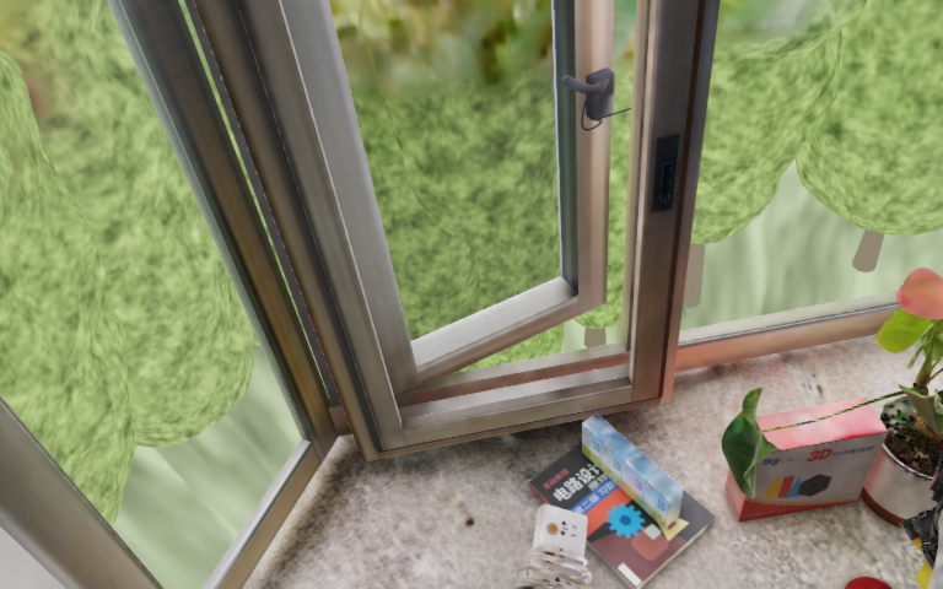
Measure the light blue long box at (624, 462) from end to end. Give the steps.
Real size ≈ 21.7 cm
Edges: (582, 423), (678, 513)
Size in the image = √((678 − 582)² + (513 − 423)²) = 132 px
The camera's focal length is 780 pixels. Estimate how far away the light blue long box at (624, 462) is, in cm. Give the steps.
Distance = focal length × real size / size in the image = 780 × 21.7 / 132 = 128.2 cm
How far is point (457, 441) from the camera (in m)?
1.448
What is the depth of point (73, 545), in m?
0.965
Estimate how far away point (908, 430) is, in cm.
125.9
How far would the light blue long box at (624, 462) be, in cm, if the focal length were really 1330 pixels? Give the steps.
Distance = focal length × real size / size in the image = 1330 × 21.7 / 132 = 218.6 cm
